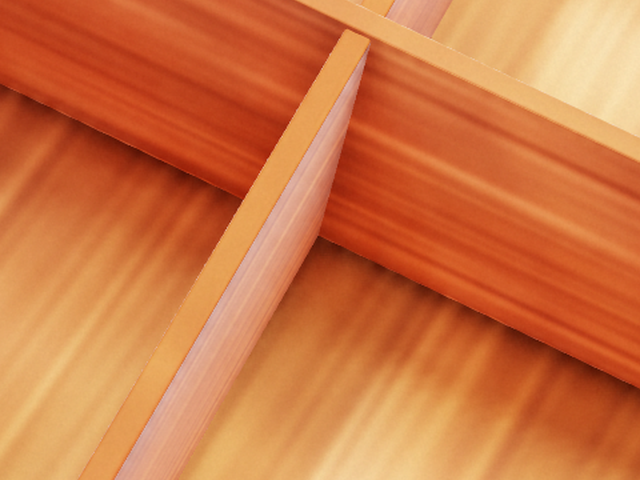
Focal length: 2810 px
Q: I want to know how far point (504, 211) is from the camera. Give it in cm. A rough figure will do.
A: roughly 35 cm
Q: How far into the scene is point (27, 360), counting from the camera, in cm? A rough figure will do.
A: roughly 36 cm
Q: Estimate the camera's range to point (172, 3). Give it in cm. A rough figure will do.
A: roughly 35 cm
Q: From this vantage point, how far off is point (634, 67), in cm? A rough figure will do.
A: roughly 40 cm
